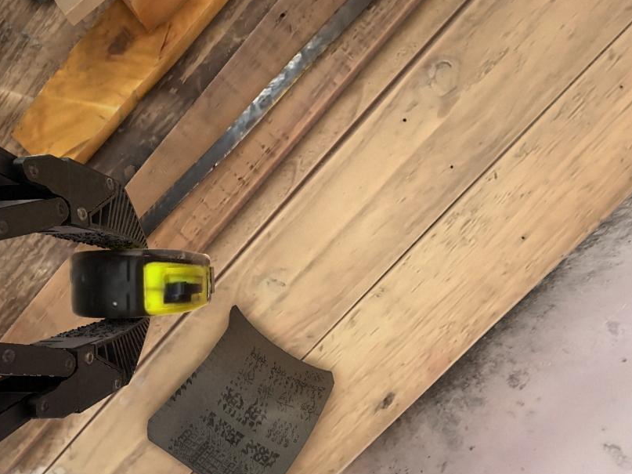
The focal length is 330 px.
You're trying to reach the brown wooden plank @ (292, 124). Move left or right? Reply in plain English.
Measured against the claw, the brown wooden plank @ (292, 124) lies right.
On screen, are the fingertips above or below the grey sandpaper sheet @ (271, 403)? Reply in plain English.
In the frame, the fingertips are above the grey sandpaper sheet @ (271, 403).
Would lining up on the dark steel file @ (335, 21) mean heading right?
yes
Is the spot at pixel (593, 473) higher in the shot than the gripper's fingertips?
No.
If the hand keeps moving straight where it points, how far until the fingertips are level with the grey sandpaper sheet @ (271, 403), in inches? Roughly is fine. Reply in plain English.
Looking down the gripper's axis, the fingertips are behind the grey sandpaper sheet @ (271, 403) by 3 inches.
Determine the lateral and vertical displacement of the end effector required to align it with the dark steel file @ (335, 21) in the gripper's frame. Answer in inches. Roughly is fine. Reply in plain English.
In the end effector's frame, pointing the fingers straight at the dark steel file @ (335, 21) calls for a shift of 5 inches to the right and 8 inches up.
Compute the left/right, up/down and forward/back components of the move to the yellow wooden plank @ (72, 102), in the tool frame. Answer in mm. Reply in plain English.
In the tool frame, the offset from the fingertips to the yellow wooden plank @ (72, 102) is 90 millimetres to the left, 145 millimetres up and 70 millimetres forward.
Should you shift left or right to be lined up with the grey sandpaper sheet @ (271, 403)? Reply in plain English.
Measured against the claw, the grey sandpaper sheet @ (271, 403) lies right.
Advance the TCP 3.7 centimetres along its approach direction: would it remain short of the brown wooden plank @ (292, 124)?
yes
